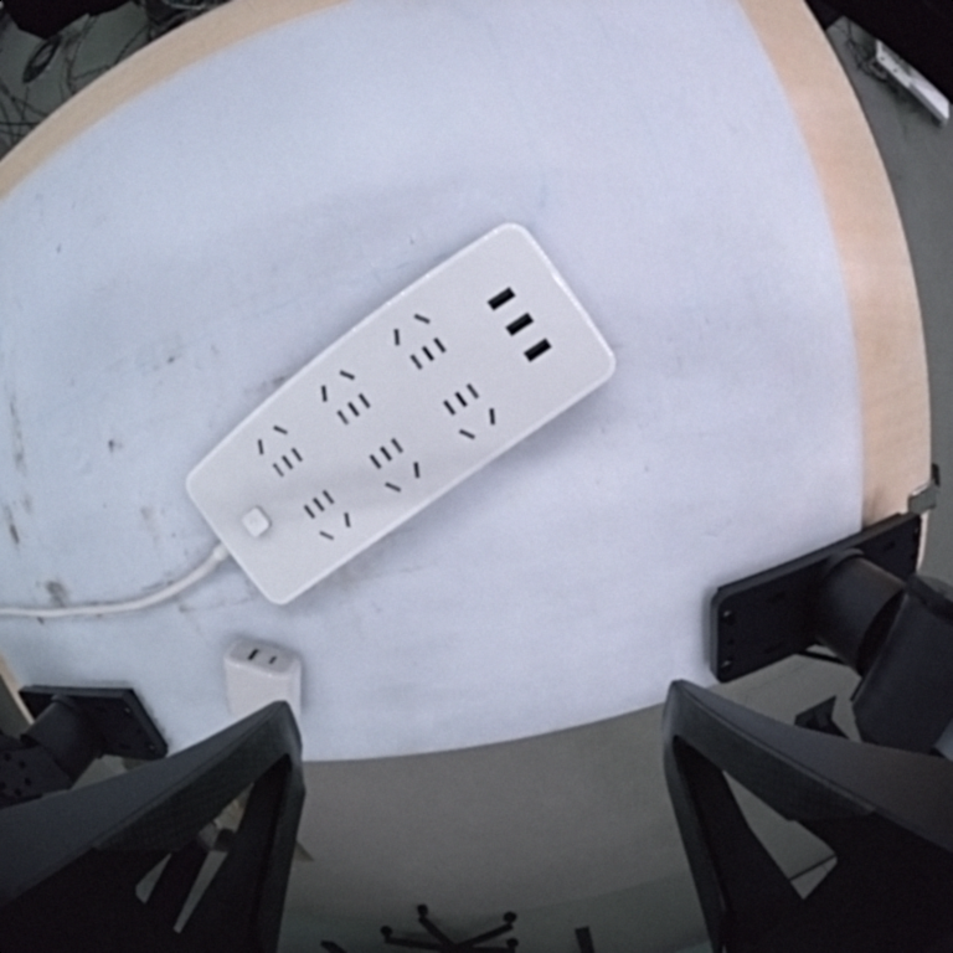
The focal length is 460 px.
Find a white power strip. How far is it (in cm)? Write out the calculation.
Pixel: (434, 374)
Opposite edges: (335, 341), (442, 494)
Size in pixels = √((442 - 335)² + (494 - 341)²) = 187 px
Real size ≈ 8.6 cm
Distance = focal length × real size / size in pixels = 460 × 8.6 / 187 = 21.2 cm
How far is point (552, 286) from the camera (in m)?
0.193
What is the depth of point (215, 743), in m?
0.061
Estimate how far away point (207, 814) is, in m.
0.048
